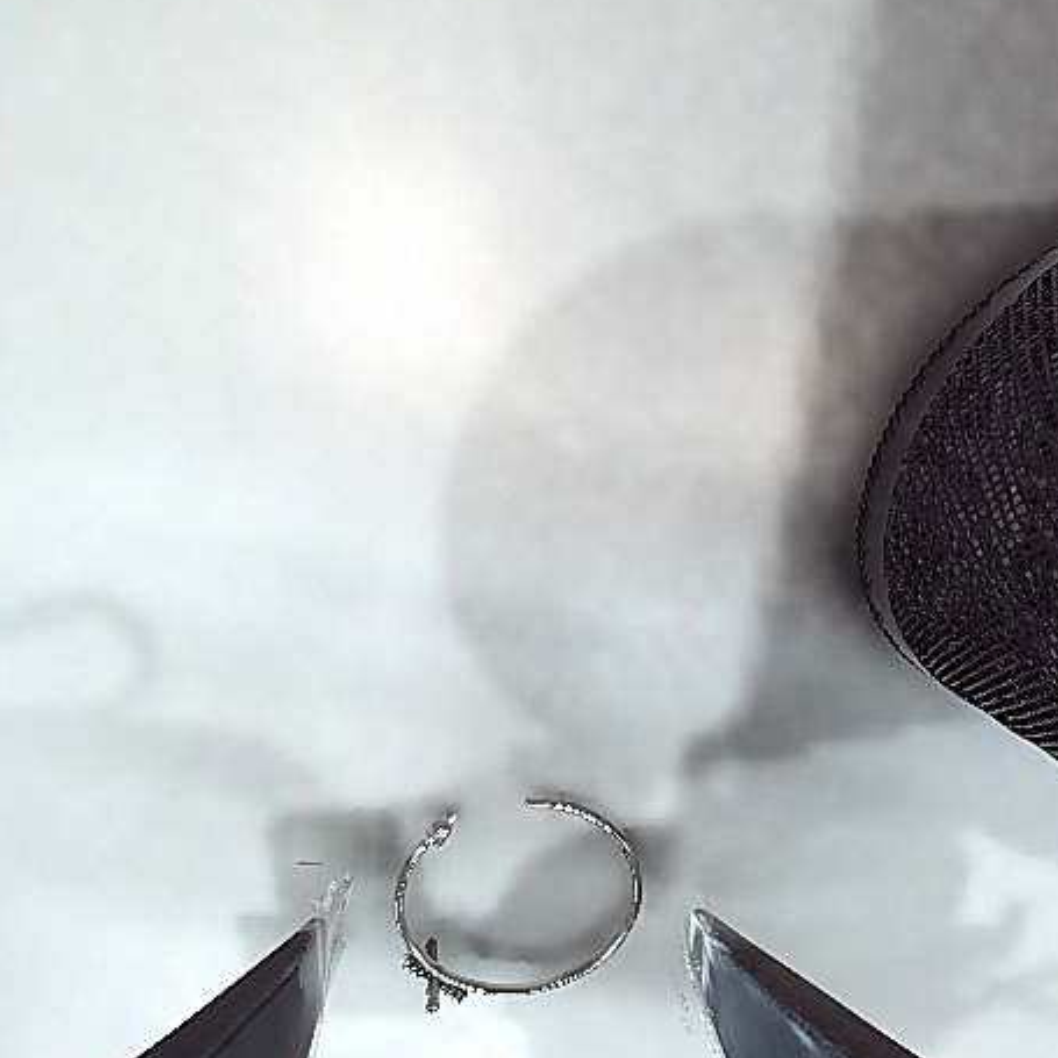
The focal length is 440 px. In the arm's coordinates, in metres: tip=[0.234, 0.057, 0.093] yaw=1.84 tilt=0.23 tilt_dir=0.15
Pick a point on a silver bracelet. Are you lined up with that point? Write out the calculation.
Silver bracelet: pixel (440, 975)
Where the gripper would land: (514, 878)
Offset right in the image ~ -0.017 m
Offset up in the image ~ -0.019 m
Image right, in the arm's axes = (cos(yaw), sin(yaw)) = (cos(1.84), sin(1.84)) = (-0.266, 0.964)
Image up, in the arm's axes = (-sin(yaw), cos(yaw)) = (-0.964, -0.266)
Move = offset right * image right + offset up * image up = -0.017 * (-0.266, 0.964) + (-0.019) * (-0.964, -0.266) = (0.023, -0.011) m
Goal = tip + move = (0.234, 0.057) + (0.023, -0.011) = (0.257, 0.046) m
Length of the move = sqrt(0.023**2 + (-0.011)**2) = 0.025 m
Lined up (within 0.02 m)? 0.025 >= 0.02, so no
